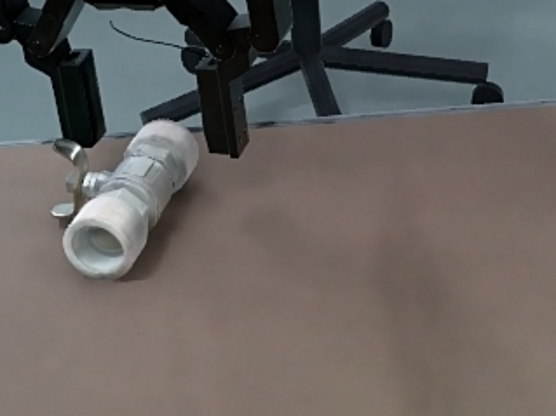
### Please compare point (544, 397) and the valve at (98, 225) and say which is nearer to the camera.
The closer one is point (544, 397).

### Please compare point (403, 310) and point (452, 164) and say which is nearer to the camera.
The closer one is point (403, 310).

### Please compare point (473, 228) and point (335, 120) and say which is nearer to the camera.
The closer one is point (473, 228).

### From the viewpoint of this shot, is point (190, 201) under 200 centimetres away? (Y/N)
Y

### What's the camera's distance to point (291, 181)? I need it in centimeters.
I'd say 70.9 centimetres.

### Find the real distance, not the image one, between point (403, 310) and the valve at (98, 225). I need it in centimeters.
Best guess: 14.3 centimetres.

### Any idea how far point (291, 181) is from point (335, 120)? I need it in centimeters.
They're about 7.5 centimetres apart.

